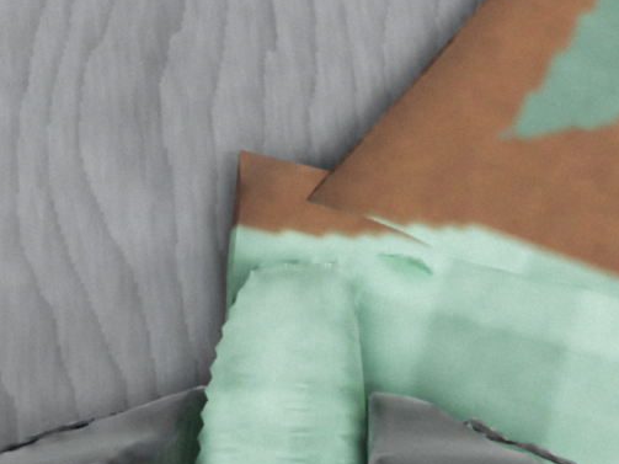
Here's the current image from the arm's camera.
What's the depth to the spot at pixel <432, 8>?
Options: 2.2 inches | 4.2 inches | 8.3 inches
4.2 inches
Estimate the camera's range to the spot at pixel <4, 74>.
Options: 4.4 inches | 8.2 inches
4.4 inches
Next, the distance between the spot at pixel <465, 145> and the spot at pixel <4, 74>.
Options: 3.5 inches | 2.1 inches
2.1 inches
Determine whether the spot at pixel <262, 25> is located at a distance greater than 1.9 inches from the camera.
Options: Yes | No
Yes
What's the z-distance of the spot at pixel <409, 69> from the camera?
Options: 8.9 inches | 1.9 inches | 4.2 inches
4.2 inches
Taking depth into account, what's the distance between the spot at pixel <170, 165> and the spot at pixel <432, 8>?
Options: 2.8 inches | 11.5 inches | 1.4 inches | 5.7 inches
1.4 inches
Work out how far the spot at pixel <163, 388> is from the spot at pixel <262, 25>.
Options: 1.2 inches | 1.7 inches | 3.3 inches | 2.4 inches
1.7 inches
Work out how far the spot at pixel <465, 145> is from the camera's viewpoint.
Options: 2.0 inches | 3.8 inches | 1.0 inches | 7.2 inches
3.8 inches
